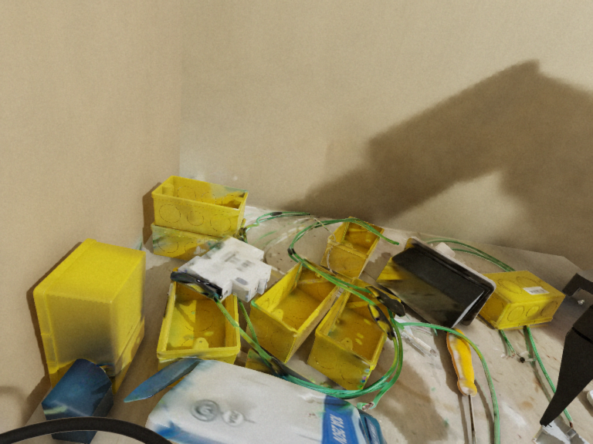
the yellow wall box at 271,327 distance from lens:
28 centimetres
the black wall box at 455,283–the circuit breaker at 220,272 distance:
27 centimetres
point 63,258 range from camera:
22 centimetres
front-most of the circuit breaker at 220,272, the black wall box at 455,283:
The circuit breaker
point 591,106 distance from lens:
50 centimetres
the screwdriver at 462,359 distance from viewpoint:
32 centimetres
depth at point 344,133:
51 centimetres
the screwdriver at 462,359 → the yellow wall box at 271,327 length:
20 centimetres
